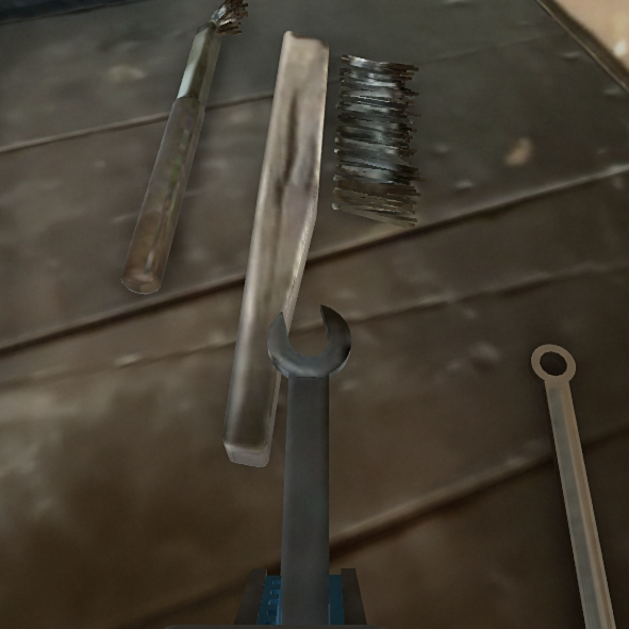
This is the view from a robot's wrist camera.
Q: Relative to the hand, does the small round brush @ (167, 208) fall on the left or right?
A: left
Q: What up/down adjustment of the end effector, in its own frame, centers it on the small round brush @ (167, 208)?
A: up 11.0 cm
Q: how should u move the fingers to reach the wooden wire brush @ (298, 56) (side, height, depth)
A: left 0.7 cm, up 19.1 cm, forward 14.7 cm
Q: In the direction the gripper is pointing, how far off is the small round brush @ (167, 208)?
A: around 10.4 cm
